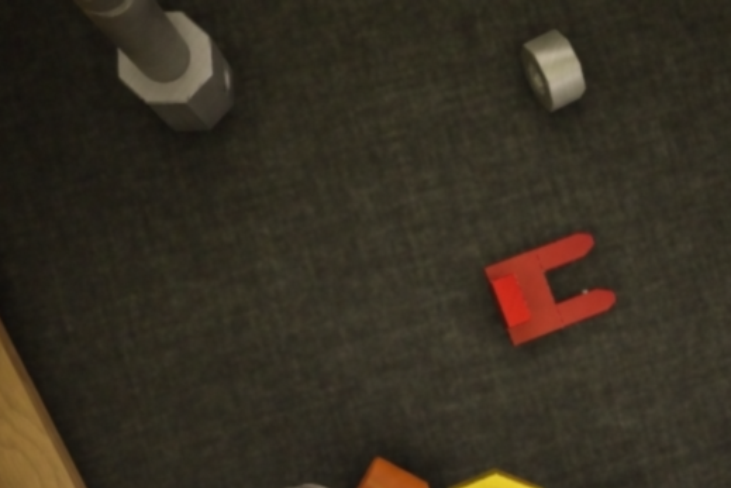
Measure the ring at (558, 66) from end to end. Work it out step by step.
Actual size ≈ 2.3 cm
Edges: (536, 37), (569, 102)
Apparent size = √((569 - 536)² + (102 - 37)²) = 73 px
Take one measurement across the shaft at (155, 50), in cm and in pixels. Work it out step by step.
Actual size ≈ 2.8 cm
Edges: (123, 83), (188, 18)
Apparent size = √((188 - 123)² + (83 - 18)²) = 92 px
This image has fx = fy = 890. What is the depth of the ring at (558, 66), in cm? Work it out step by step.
Distance = focal length · actual size / apparent size = 890 · 2.3 / 73 = 28.0 cm
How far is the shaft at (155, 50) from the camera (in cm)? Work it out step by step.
Distance = focal length · actual size / apparent size = 890 · 2.8 / 92 = 27.1 cm
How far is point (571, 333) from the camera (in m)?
0.302
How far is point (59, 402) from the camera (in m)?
0.294
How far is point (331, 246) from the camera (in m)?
0.299
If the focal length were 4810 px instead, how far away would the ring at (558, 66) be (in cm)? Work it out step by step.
Distance = focal length · actual size / apparent size = 4810 · 2.3 / 73 = 151.5 cm
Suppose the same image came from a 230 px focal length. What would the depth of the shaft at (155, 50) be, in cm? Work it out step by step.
Distance = focal length · actual size / apparent size = 230 · 2.8 / 92 = 7.0 cm
